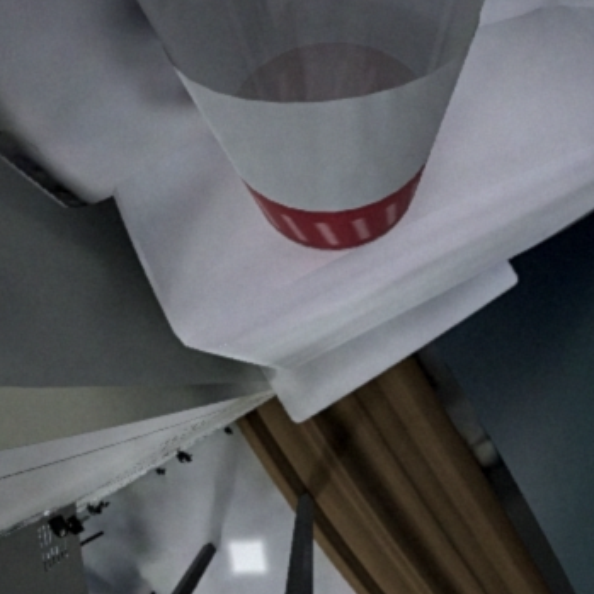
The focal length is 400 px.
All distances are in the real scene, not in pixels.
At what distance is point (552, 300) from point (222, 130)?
1418mm

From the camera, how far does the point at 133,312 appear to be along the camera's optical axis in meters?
0.252

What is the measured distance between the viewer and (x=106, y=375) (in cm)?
16.8

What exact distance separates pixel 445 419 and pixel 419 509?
0.346 meters

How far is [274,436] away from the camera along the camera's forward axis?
1.354 metres

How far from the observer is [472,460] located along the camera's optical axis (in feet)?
3.561

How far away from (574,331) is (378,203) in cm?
141.4

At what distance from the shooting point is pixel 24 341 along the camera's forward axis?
11.9cm

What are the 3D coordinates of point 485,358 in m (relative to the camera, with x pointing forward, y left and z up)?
(1.148, -0.600, -0.193)

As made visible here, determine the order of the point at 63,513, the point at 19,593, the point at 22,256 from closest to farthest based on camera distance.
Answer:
the point at 22,256
the point at 19,593
the point at 63,513

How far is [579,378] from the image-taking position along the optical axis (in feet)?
3.643

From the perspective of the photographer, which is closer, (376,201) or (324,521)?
(376,201)

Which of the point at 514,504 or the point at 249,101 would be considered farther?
the point at 514,504

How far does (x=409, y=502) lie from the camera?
116.6 centimetres

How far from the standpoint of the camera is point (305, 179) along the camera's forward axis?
87mm

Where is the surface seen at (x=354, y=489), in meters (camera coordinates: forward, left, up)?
(1.241, -0.185, -0.663)

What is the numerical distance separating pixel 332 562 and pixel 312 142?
1.606m

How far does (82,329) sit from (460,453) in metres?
1.214

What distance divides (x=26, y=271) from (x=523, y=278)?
54.17 inches

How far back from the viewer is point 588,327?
1145 mm

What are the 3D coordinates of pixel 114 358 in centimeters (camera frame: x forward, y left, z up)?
(18.7, 9.4, -2.9)

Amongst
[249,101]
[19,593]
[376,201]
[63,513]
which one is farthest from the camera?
[63,513]
